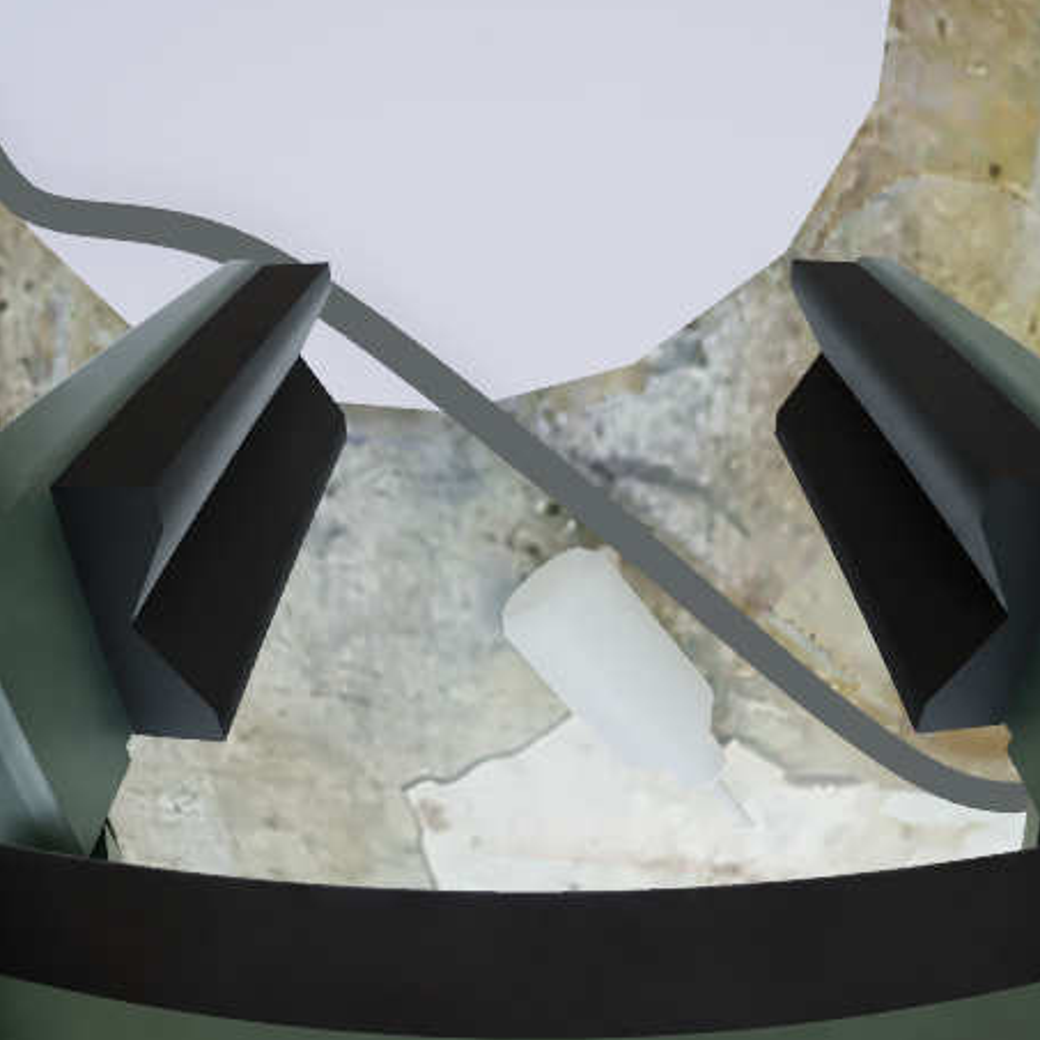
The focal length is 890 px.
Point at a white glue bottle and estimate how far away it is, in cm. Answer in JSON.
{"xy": [575, 627], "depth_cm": 17.5}
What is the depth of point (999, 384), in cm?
6.2
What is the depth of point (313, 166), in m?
0.175
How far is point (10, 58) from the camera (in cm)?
17.0
